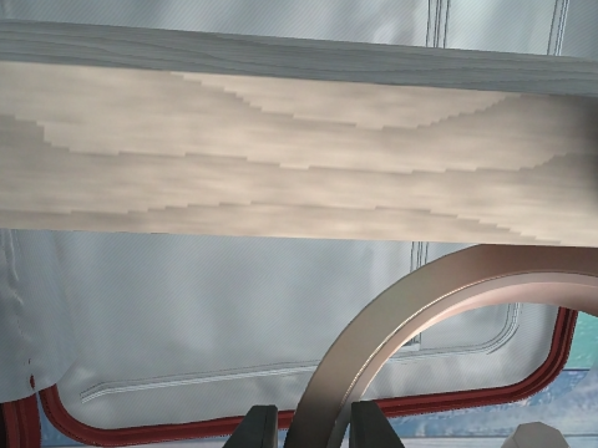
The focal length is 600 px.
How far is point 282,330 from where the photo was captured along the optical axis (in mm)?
479

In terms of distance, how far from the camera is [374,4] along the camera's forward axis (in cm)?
38.1

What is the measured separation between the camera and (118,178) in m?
0.062

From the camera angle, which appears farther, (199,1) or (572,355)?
(572,355)

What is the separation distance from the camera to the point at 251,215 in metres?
0.065

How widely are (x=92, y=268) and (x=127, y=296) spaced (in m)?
0.033

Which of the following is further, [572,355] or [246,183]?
[572,355]

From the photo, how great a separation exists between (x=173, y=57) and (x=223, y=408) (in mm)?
462

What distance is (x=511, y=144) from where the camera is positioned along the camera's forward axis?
2.46 inches

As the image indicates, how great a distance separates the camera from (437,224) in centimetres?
6.7

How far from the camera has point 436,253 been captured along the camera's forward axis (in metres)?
0.465

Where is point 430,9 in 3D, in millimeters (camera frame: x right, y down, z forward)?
(84, -138, 384)

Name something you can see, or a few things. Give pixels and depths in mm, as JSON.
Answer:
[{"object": "pole", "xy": [143, 107], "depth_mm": 59}]

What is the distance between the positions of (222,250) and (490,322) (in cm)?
23.3

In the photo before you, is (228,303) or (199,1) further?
(228,303)

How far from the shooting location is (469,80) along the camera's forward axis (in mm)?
62

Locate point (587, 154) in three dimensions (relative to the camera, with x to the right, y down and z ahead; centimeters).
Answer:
(3.1, -0.7, 6.3)
